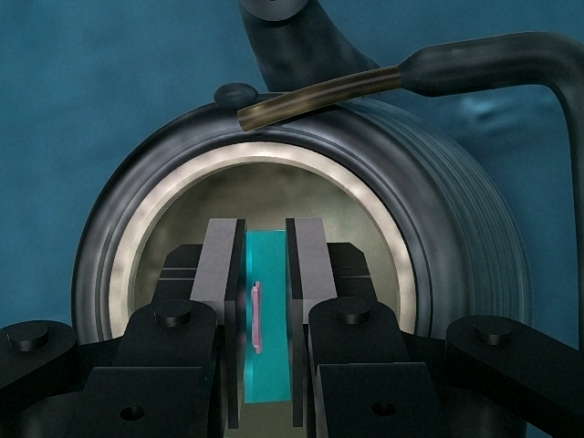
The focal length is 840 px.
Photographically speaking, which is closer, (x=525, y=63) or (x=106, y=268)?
(x=525, y=63)

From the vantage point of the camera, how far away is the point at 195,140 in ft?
0.526

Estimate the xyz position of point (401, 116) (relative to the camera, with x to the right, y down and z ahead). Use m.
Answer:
(0.023, -0.021, 0.176)

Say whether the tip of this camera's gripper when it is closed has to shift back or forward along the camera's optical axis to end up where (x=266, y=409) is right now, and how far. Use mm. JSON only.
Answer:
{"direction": "forward", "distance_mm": 52}

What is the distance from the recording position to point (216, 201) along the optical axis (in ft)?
0.694

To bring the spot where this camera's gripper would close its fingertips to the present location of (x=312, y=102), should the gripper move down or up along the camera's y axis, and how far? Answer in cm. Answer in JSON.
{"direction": "up", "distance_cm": 3.2}

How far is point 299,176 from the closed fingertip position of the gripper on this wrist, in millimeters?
58

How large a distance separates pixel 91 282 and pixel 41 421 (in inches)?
2.34

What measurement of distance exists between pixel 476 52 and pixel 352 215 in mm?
67

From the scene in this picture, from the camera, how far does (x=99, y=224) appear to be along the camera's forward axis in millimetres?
165

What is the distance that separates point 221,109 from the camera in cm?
15.9

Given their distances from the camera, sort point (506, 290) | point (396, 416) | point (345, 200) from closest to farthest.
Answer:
point (396, 416), point (506, 290), point (345, 200)

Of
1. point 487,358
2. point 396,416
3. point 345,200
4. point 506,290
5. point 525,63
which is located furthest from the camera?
point 345,200

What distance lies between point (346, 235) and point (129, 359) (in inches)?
4.14

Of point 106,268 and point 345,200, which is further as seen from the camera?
point 345,200

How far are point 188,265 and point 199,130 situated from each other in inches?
1.16

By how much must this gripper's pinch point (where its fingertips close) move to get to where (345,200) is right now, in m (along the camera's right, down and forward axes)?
(0.018, -0.016, 0.050)

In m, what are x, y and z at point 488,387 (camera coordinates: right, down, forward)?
(0.024, 0.021, 0.104)

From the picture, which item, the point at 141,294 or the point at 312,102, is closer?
the point at 312,102

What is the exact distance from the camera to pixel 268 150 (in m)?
0.156

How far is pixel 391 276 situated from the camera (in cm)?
20.0

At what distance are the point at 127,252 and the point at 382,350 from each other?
0.071m

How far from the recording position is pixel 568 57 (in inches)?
5.57

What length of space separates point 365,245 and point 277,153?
5.4 cm

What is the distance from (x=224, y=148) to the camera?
6.24 inches

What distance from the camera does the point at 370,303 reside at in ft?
0.391

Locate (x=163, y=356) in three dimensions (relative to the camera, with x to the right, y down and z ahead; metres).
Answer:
(-0.016, 0.017, 0.106)
